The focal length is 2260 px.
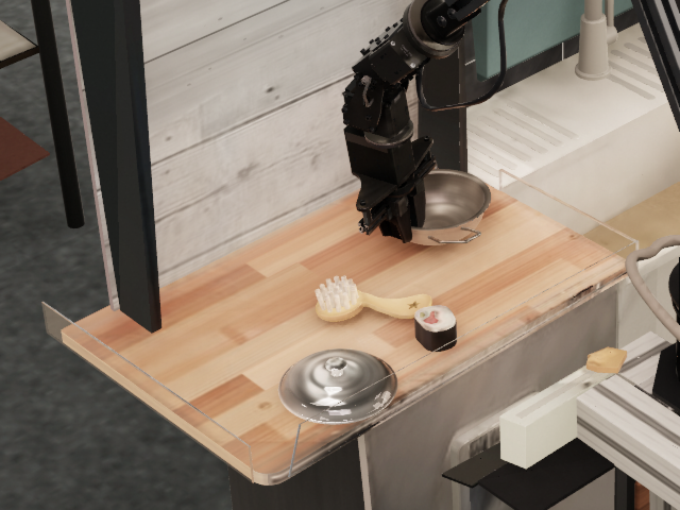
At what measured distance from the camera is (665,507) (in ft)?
5.489

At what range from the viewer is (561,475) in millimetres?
1622

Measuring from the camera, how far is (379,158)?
5.877 ft

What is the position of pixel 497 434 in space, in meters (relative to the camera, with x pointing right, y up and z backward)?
(0.126, -0.143, -1.806)

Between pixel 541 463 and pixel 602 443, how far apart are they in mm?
47

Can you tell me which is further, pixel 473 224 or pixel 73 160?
pixel 73 160

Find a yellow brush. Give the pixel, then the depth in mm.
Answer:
(336, 303), 1788 mm

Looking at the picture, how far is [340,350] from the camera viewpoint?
1.754m

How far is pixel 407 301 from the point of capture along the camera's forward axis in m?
1.807

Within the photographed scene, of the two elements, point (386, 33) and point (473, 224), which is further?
point (473, 224)

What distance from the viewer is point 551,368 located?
1834 millimetres

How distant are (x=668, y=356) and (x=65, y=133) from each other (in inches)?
53.51

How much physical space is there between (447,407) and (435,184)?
237 millimetres

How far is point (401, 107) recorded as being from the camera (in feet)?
5.793

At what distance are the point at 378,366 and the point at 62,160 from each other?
4.021 feet

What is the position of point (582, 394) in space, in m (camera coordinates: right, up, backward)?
(0.176, -0.101, -1.637)

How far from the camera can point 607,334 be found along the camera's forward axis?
6.124ft
